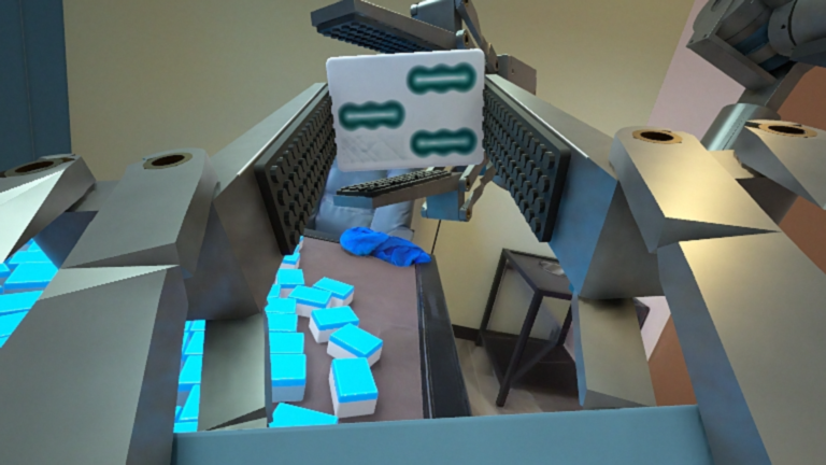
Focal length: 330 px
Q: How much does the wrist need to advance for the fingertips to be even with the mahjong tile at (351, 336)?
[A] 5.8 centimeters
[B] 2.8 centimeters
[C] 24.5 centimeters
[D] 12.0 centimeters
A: D
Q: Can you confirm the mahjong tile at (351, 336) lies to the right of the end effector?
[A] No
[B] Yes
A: A
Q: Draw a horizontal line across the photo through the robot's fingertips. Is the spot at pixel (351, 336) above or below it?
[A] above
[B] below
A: B
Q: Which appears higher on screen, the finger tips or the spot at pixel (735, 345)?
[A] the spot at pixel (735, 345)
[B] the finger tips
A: B
